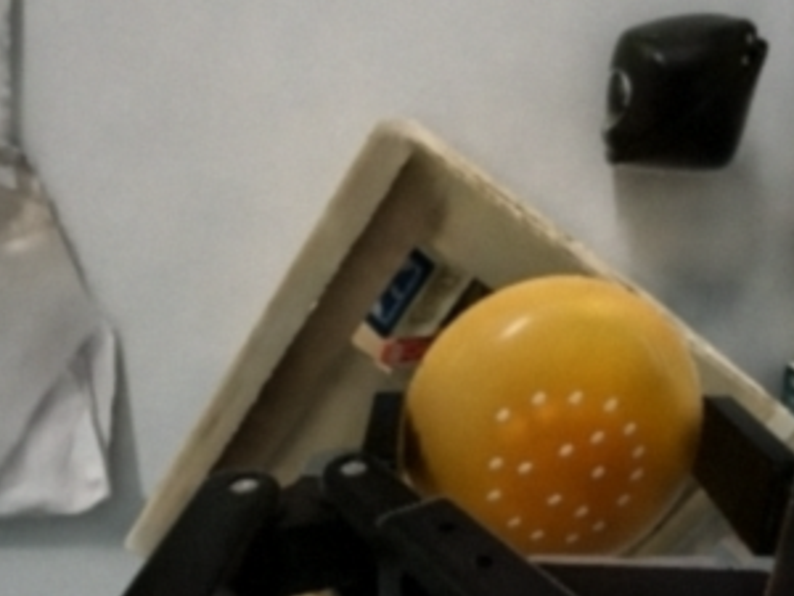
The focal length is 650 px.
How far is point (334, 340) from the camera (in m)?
0.178
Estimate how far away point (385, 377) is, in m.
0.181
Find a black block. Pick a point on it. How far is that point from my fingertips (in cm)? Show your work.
Where the fingertips would meet: at (543, 420), depth ~ 17.2 cm
Black block: at (710, 72), depth ~ 22.3 cm
Ahead = object depth - fingertip depth = 22.3 - 17.2 = 5.1 cm
Right of the fingertips ~ 6.6 cm
Down from the fingertips ~ -11.5 cm
Total distance = sqrt(ahead**2 + right**2 + down**2) = sqrt(5.1**2 + 6.6**2 + (-11.5)**2) = 14.2 cm
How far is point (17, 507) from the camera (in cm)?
33.2
